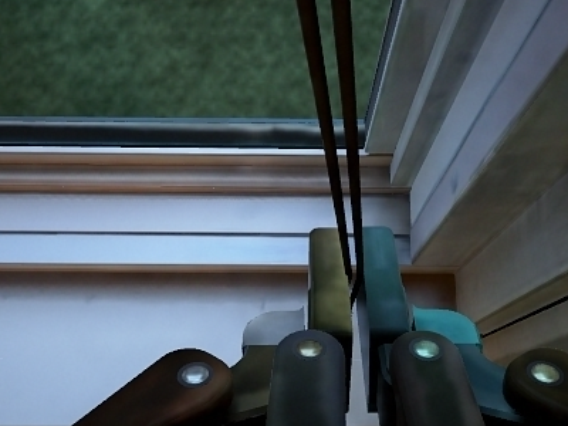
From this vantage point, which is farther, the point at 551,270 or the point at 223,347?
the point at 223,347

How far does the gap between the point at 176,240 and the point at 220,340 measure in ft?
0.205

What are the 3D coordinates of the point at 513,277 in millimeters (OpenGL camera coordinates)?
(100, -28, -300)

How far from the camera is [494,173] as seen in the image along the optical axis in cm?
24.9

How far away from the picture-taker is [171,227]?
1.310ft

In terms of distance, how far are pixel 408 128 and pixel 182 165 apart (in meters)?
0.136

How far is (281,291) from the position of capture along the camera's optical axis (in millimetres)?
408

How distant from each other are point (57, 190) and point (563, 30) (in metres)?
0.310

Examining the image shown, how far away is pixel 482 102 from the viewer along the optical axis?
0.248 meters

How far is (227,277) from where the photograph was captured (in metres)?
0.411

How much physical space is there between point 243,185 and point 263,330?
27.2 cm

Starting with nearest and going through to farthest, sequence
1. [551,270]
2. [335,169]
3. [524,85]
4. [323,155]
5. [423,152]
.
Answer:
1. [335,169]
2. [524,85]
3. [551,270]
4. [423,152]
5. [323,155]

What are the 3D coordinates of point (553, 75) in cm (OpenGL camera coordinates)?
(7.0, 3.6, -18.0)

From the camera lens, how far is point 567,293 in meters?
0.274

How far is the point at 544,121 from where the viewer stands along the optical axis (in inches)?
8.10

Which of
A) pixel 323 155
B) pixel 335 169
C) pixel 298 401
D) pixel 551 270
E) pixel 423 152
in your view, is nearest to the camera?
pixel 335 169

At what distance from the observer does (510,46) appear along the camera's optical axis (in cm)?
21.6

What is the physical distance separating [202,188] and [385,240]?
0.261 metres

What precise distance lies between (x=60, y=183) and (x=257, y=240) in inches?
4.59

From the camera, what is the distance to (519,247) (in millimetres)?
293

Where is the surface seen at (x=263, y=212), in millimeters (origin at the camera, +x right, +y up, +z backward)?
(-12, 0, -401)

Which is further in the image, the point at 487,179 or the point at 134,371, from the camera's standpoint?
the point at 134,371

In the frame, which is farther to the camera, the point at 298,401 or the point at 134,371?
the point at 134,371
